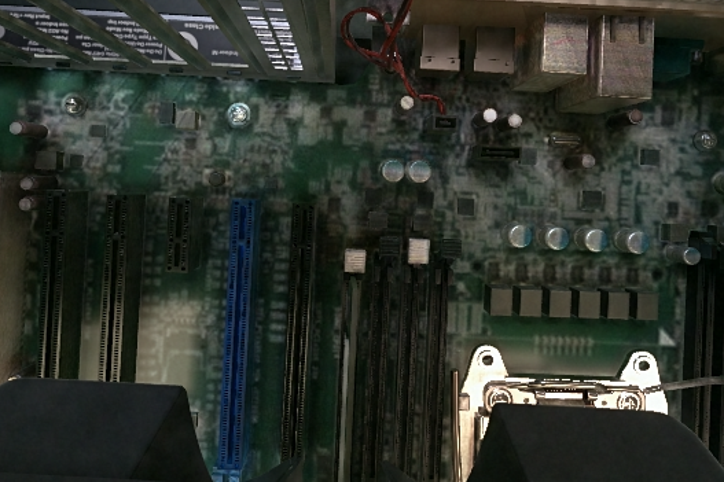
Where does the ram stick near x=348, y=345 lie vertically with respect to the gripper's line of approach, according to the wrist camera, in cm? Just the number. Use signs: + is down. -3.5
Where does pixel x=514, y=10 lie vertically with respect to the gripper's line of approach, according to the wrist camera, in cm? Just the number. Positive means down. -13.3
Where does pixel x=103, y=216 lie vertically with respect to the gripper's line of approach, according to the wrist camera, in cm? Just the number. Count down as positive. -6.4
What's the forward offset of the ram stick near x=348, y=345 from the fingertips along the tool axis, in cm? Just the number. 1.4
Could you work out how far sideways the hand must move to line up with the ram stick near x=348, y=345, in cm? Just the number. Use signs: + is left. -0.2
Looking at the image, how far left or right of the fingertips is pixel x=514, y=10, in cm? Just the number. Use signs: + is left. -5.2
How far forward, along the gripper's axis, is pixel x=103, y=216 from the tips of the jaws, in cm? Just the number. 4.6
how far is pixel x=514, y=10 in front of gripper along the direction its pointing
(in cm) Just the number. 4.5
